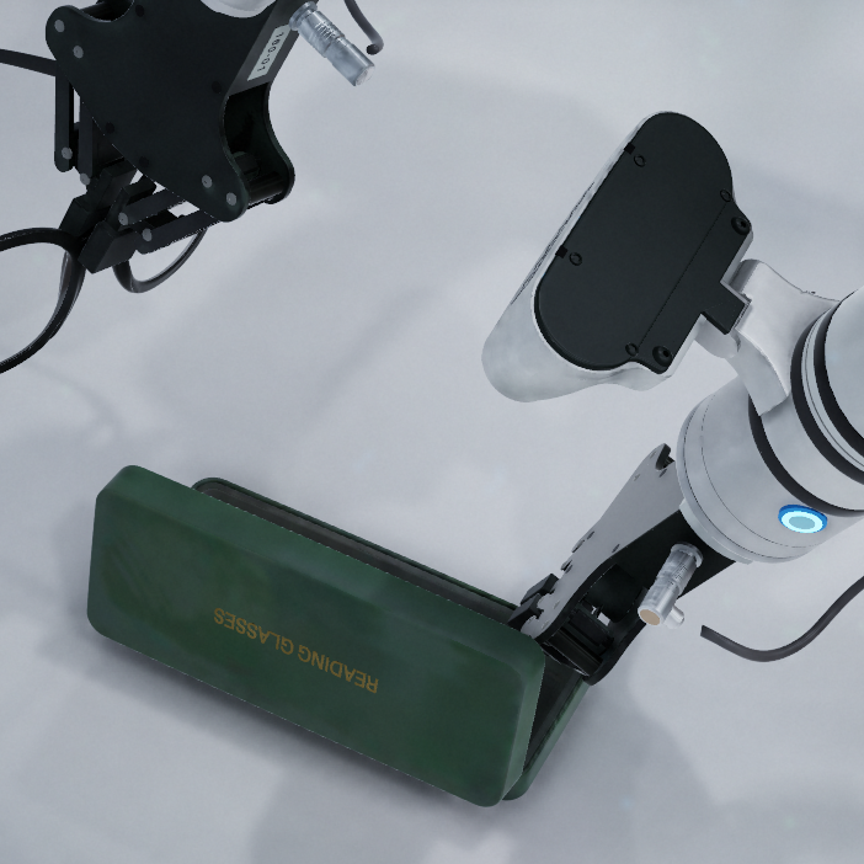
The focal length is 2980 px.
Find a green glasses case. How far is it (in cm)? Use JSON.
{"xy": [160, 560], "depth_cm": 98.9}
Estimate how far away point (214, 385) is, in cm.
111.9
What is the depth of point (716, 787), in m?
1.02
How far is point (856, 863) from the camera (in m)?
1.00
